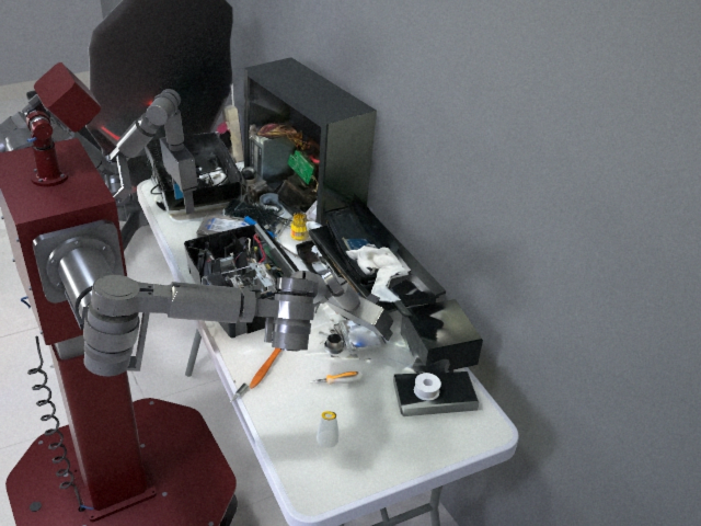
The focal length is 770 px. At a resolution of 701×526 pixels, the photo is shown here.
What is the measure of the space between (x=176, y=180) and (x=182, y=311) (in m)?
0.839

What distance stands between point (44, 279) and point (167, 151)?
718 mm

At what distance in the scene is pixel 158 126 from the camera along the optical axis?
1930 mm

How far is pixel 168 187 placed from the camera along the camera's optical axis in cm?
235.3

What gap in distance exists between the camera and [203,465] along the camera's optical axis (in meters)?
2.082

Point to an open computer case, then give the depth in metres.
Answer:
[325, 127], 2.000 metres

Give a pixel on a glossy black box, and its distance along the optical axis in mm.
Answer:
[444, 334], 1803 mm

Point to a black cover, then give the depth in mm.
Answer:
[370,229], 2072 mm

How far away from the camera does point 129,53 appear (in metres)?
2.458

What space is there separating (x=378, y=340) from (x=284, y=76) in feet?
2.776

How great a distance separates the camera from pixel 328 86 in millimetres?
2178

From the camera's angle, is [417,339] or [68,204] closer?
[68,204]

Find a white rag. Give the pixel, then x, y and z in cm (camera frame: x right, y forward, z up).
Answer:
[375, 256], at (6.2, 195.1, 1.5)

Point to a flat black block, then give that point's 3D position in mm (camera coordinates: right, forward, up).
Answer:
(463, 392), at (255, 1735, -292)

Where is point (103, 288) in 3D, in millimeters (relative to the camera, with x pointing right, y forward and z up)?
(-387, 1208, -40)

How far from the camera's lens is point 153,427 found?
2.173 meters

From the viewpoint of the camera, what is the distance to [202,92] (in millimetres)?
2785

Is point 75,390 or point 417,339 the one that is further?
point 417,339

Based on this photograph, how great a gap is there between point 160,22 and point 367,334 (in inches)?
49.54

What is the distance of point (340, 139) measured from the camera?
2.050 metres

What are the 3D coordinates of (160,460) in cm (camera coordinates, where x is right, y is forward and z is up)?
(-51.4, 208.5, -53.5)

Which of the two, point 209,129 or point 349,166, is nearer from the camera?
point 349,166
